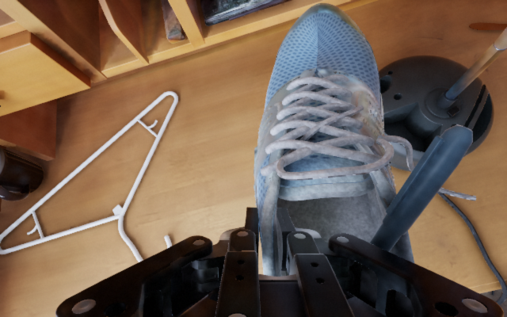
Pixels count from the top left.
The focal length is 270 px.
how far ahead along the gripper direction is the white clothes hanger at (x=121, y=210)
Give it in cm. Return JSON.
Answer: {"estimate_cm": 27.0}
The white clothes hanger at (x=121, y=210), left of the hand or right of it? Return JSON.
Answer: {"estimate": "left"}
